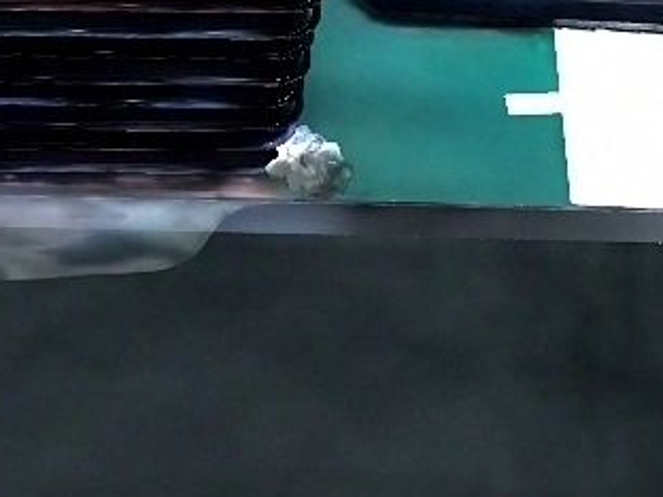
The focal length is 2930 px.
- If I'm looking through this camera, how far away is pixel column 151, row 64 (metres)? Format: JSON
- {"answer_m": 1.50}
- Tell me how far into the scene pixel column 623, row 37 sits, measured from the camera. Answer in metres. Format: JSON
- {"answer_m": 1.66}
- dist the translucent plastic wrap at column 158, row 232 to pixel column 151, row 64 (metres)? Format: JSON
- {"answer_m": 0.09}
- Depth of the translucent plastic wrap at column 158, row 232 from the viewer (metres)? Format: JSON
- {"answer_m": 1.53}
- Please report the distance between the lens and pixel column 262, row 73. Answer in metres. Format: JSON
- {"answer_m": 1.51}
